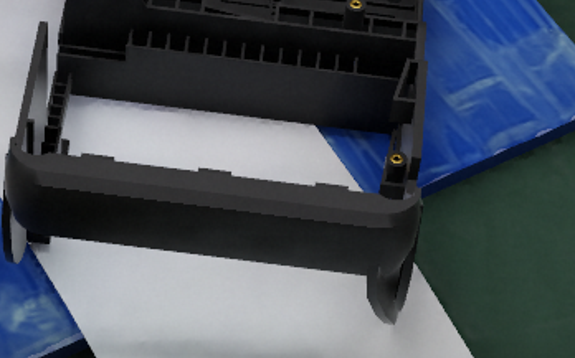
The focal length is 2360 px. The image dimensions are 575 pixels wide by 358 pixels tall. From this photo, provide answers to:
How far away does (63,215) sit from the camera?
41.9 centimetres

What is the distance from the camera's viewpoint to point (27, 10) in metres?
0.506

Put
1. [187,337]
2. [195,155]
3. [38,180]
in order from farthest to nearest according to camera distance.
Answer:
[195,155] → [187,337] → [38,180]

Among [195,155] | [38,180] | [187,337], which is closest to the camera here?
[38,180]

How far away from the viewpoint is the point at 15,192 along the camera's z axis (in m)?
0.418

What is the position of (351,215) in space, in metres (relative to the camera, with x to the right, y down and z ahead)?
(0.011, 0.006, 0.415)

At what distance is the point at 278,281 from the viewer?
18.22 inches

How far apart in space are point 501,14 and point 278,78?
63 mm

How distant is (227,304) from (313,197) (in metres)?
0.049

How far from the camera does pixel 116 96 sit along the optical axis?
489 millimetres

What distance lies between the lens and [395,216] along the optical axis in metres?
0.416

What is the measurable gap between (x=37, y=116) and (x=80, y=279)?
3.4 centimetres

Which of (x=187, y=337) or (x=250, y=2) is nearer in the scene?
(x=187, y=337)

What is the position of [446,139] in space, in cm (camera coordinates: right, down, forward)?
(3.3, -0.8, 49.3)

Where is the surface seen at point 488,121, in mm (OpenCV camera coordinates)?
(42, -12, 497)

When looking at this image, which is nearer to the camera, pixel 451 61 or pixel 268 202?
pixel 268 202

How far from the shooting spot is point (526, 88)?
504 mm

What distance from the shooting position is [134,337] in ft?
1.481

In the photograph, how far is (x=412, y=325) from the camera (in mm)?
458

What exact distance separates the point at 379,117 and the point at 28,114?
8.4cm

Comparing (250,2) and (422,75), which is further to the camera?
(250,2)

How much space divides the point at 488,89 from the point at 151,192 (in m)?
0.112

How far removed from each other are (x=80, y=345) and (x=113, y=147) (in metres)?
0.048
